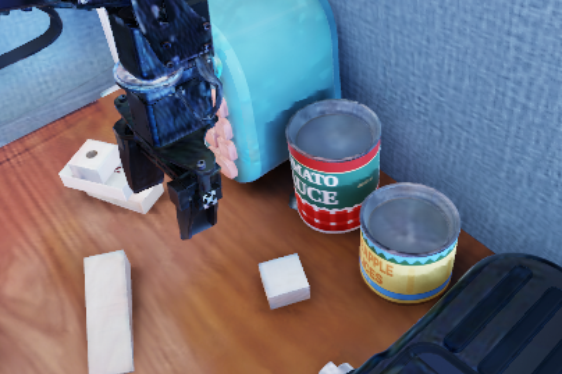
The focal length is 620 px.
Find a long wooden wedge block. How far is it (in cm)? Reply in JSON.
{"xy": [106, 331], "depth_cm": 42.3}
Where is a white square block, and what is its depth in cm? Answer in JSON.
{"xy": [277, 285], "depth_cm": 43.0}
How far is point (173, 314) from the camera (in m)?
0.438
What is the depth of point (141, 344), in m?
0.424
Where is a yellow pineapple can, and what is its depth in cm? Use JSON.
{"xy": [409, 244], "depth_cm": 40.6}
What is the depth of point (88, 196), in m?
0.526
